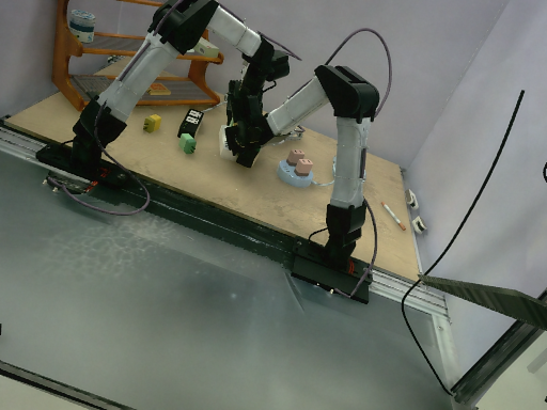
Distance of the wooden shelf rack at (x=62, y=76) from camera < 70 centimetres? (Y/N) N
How far back from the lens is the black power strip at (x=190, y=121) (centimeters)? Just the number. 137
Assess if point (x=259, y=243) is at a larger distance from the camera than the green plug at (x=187, y=142). (Y/N) N
